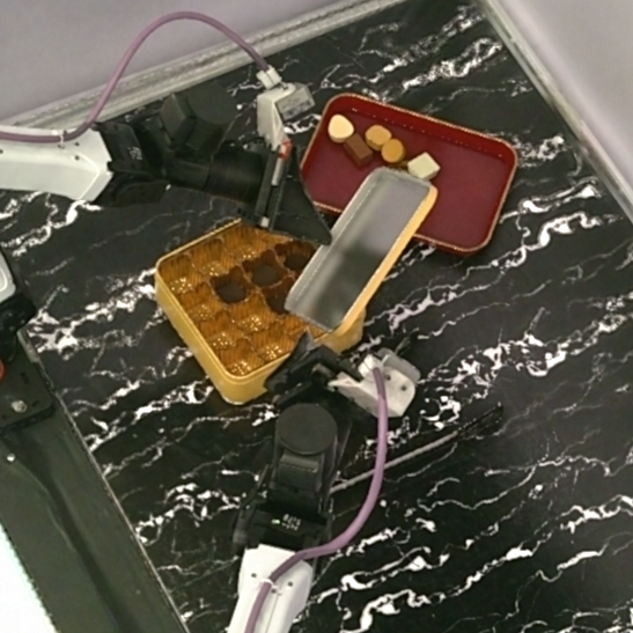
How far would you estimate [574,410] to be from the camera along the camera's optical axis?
8.692 feet

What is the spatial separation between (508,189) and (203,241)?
38.4 centimetres

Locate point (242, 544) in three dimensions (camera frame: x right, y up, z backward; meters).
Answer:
(-0.068, -0.211, -2.172)

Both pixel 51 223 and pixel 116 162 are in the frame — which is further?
pixel 51 223

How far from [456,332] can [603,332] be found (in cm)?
17.0

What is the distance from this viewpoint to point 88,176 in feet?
7.798

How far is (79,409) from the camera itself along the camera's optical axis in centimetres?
261.7

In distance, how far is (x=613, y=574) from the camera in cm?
254.6

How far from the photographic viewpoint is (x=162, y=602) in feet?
8.193

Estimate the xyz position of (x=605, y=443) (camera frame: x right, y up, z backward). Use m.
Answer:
(0.324, -0.143, -2.629)

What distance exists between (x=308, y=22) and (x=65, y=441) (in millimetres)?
677

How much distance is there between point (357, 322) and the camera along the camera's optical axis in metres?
2.634

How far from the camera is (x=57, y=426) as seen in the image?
2600mm

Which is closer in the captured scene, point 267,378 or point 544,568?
point 267,378

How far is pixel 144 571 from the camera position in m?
2.515

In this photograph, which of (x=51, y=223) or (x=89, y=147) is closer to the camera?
(x=89, y=147)

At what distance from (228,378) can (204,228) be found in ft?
0.778
